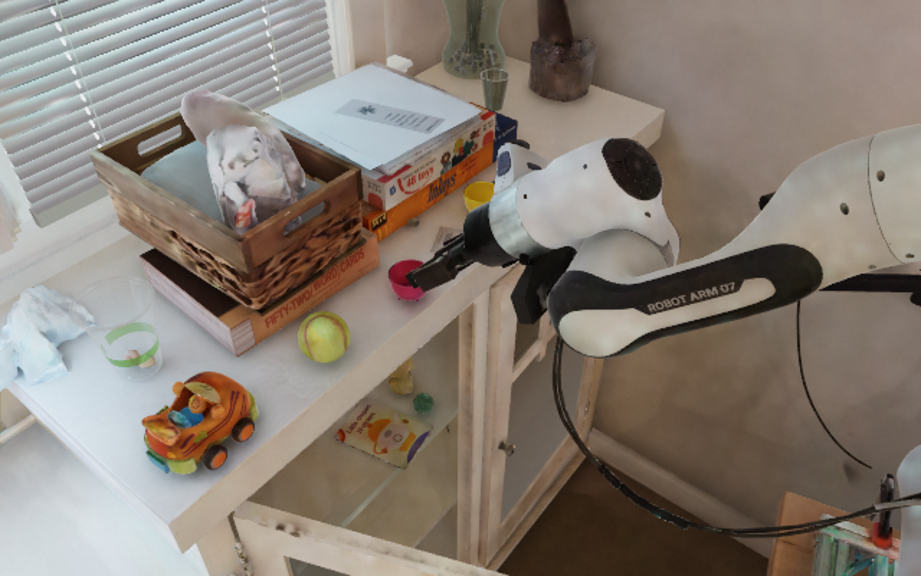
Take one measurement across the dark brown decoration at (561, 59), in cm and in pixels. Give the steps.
Real size: about 15.5 cm
Opposite edges: (556, 100), (568, 15)
Apparent size = sqrt((568 - 556)^2 + (100 - 15)^2) = 86 px
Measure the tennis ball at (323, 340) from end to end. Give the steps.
Real size: about 6.3 cm
Opposite edges: (323, 311), (323, 362)
Apparent size = 362 - 311 = 51 px
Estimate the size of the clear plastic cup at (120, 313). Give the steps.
Real size: about 12.4 cm
Opposite edges: (94, 282), (162, 361)
Apparent size = sqrt((162 - 94)^2 + (361 - 282)^2) = 104 px
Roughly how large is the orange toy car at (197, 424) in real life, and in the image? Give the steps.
Real size: about 12.1 cm
Opposite edges: (156, 466), (239, 383)
Apparent size = sqrt((239 - 156)^2 + (466 - 383)^2) = 117 px
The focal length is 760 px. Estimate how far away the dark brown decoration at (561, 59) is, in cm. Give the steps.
Depth = focal length * real size / apparent size = 760 * 15.5 / 86 = 137.0 cm
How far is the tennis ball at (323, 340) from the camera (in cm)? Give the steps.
Depth = focal length * real size / apparent size = 760 * 6.3 / 51 = 93.9 cm
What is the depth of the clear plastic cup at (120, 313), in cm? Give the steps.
Depth = focal length * real size / apparent size = 760 * 12.4 / 104 = 90.6 cm
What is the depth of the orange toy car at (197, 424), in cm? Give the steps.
Depth = focal length * real size / apparent size = 760 * 12.1 / 117 = 78.6 cm
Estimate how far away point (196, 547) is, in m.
0.89
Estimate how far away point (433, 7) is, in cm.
150.0
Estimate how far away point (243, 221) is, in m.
0.85
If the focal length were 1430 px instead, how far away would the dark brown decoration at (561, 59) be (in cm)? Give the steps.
Depth = focal length * real size / apparent size = 1430 * 15.5 / 86 = 257.7 cm
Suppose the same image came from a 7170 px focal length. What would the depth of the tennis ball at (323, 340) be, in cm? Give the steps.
Depth = focal length * real size / apparent size = 7170 * 6.3 / 51 = 885.7 cm
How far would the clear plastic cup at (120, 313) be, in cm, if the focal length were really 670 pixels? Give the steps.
Depth = focal length * real size / apparent size = 670 * 12.4 / 104 = 79.9 cm
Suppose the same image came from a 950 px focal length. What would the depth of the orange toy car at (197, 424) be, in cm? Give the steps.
Depth = focal length * real size / apparent size = 950 * 12.1 / 117 = 98.2 cm
